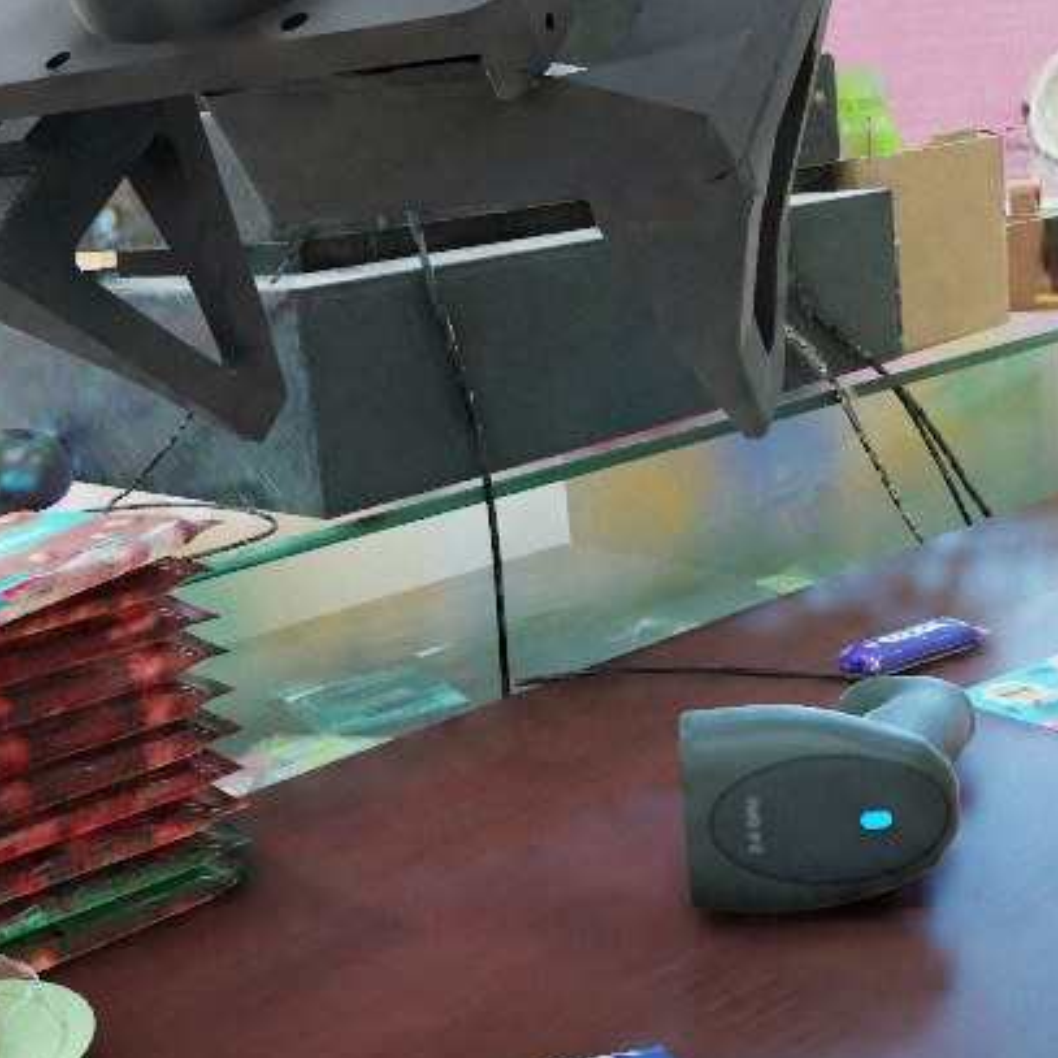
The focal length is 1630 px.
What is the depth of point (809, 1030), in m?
0.467
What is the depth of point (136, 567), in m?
0.549
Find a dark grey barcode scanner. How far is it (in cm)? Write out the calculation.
Location: (890, 742)
Opposite edges: (683, 806), (959, 783)
Apparent span = sqrt((959 - 683)^2 + (806 - 783)^2) = 277 px
True span: about 8.7 cm
Distance from the camera = focal length * true span / apparent span = 1630 * 8.7 / 277 = 51.2 cm
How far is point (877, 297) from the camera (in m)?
0.927
